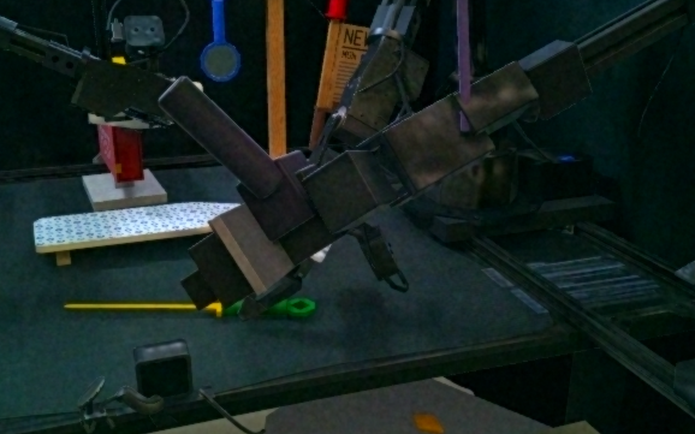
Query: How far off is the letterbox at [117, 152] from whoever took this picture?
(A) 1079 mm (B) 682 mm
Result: A
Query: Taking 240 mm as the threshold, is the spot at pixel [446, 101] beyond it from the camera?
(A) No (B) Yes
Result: B
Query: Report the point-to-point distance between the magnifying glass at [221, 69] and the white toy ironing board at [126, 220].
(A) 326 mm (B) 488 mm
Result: A
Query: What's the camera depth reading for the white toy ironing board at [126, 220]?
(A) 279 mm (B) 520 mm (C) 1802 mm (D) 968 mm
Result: D
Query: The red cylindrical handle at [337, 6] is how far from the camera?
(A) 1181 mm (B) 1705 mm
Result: A
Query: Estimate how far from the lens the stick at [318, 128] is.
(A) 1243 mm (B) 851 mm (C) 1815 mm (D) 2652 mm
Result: A
